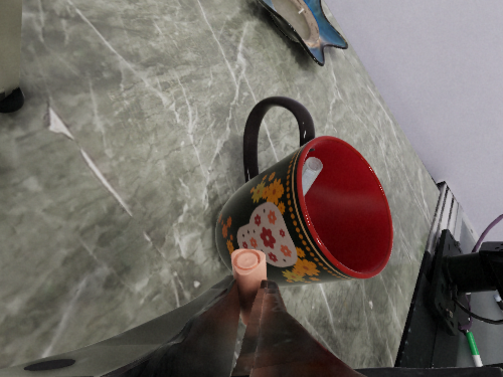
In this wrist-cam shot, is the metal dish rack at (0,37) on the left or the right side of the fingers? left
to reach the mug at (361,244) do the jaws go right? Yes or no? yes
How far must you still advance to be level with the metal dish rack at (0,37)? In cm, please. roughly 9.5 cm
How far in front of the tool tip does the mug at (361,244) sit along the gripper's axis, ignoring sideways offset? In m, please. roughly 0.105 m
